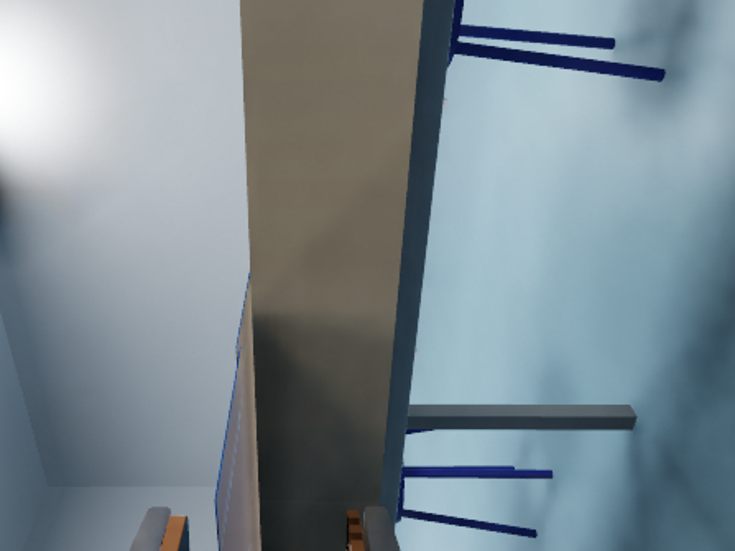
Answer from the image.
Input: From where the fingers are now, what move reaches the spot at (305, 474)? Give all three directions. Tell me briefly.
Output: Looks like 0.7 cm right, 0.2 cm up and 1.9 cm forward.
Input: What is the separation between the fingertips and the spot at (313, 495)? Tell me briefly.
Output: 2.3 cm from the fingertips.
